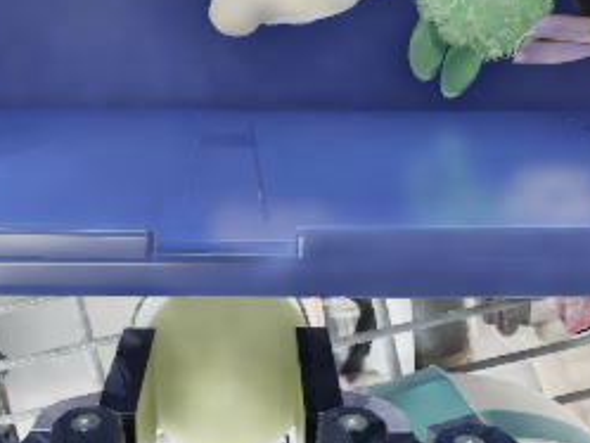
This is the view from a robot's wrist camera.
**Question:** What's the straight distance from the spot at <145, 228> over to the spot at <276, 271>? Measure in inches. Leave out the unit.
**Answer:** 0.9

**Question:** How far is it from the spot at <434, 95> over to the spot at <131, 375>? Measure in inches. Leave out the unit.
**Answer:** 5.9

**Question:** Let me know the depth of the spot at <276, 271>. Measure in inches. Leave out the unit.
**Answer:** 5.0

**Question:** For the spot at <434, 95> and the spot at <95, 441>, whose distance to the camera is larger?
**Answer:** spot at <434, 95>

**Question:** Checking: how far is the spot at <107, 48> from my camera right now? Measure in inches. Leave out the unit.
**Answer:** 9.6

**Question:** How far back from the lens is the spot at <145, 228>? Measure in inches. Leave out the unit.
**Answer:** 4.9

**Question:** Nearer to camera: the spot at <553, 159>, or the spot at <131, 375>?
**Answer:** spot at <131, 375>

